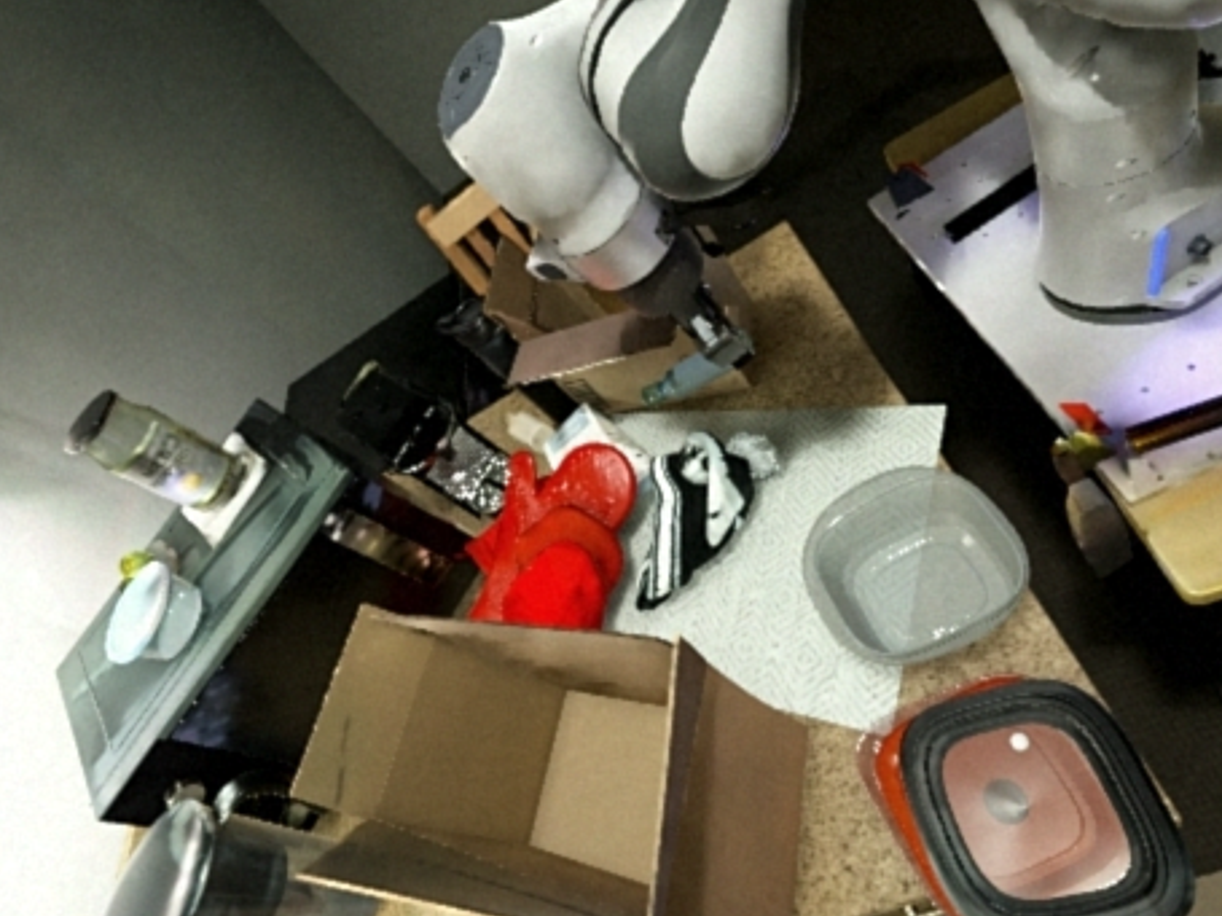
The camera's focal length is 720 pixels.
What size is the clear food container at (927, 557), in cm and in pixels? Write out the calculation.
Physical size ≈ 18.4 cm
Opposite edges: (816, 612), (1004, 518)
Size in the image = √((1004 − 816)² + (612 − 518)²) = 210 px
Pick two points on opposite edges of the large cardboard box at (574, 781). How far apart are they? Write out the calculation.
Physical size ≈ 44.6 cm
Opposite edges: (303, 758), (802, 802)
Size in the image = √((802 − 303)² + (802 − 758)²) = 501 px
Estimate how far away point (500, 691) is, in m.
0.788
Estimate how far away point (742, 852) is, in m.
0.570
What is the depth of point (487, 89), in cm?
41.0
